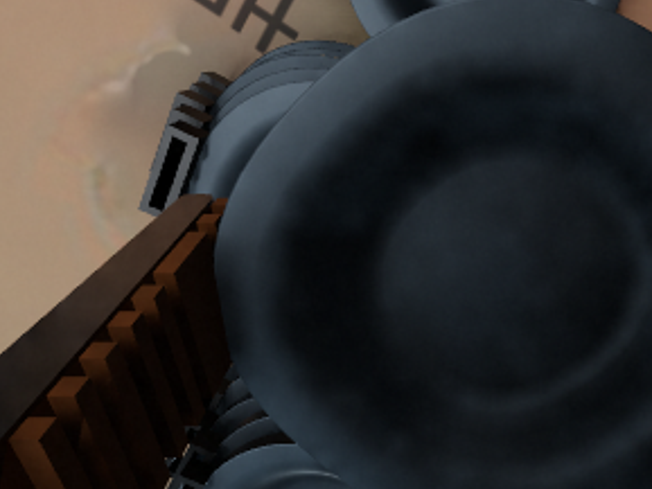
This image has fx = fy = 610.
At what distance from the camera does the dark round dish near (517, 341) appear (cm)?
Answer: 7.4 centimetres
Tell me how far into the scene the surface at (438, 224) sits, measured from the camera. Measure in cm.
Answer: 7.1 centimetres
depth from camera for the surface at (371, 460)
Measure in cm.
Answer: 7.6 centimetres
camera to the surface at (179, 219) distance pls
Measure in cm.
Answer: 7.4 centimetres
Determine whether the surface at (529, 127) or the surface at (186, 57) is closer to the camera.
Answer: The surface at (529, 127)
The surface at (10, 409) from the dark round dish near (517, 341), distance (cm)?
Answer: 5.1 centimetres
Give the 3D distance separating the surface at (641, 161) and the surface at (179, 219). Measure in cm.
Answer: 5.1 centimetres
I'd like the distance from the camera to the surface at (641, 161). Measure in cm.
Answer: 5.9 centimetres
